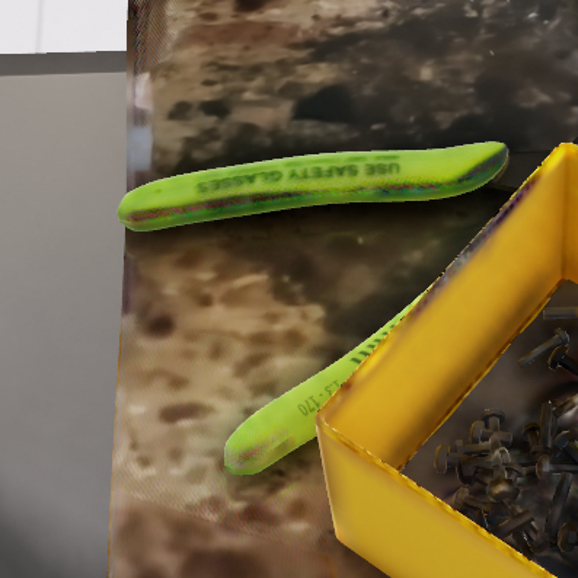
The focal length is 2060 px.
Question: Pixel (227, 37) from the green wire cutters at (361, 178), distance? A rough figure will do. Spell it out.
Answer: Seven centimetres.

Question: How far away from the viewer does pixel (507, 53) sit? A rough figure will do. Spell it out.
Answer: Fifty-three centimetres.

Question: Taking depth into account, what's the distance between pixel (309, 249) and pixel (507, 53)? A rough figure will do. Spell it out.
Answer: Eight centimetres.

Question: Out of pixel (93, 331) and pixel (131, 494), which one is the farther away?
Answer: Pixel (93, 331).

Question: Find the real distance, not the image one, between pixel (9, 521) and pixel (131, 494). A rough figure will do. Spell it out.
Answer: Sixty-three centimetres.

